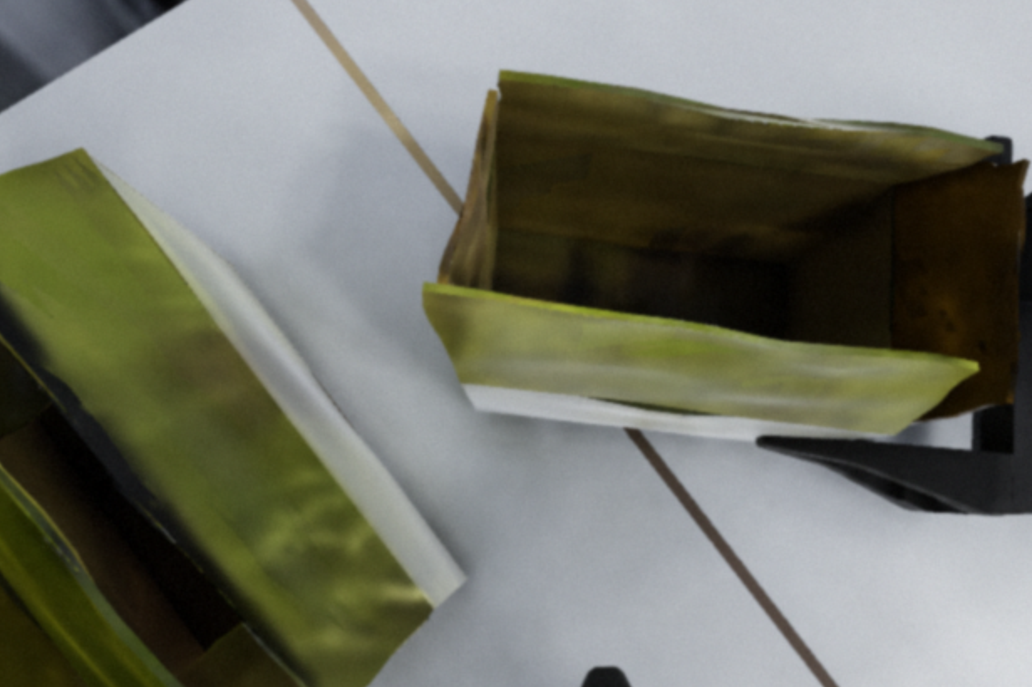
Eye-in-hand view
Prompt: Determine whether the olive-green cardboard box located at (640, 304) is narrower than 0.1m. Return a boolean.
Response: false

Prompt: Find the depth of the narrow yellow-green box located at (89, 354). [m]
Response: 0.172m

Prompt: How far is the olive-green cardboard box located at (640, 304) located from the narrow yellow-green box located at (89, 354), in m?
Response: 0.194m

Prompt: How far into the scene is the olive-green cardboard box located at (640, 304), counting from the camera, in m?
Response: 0.301m

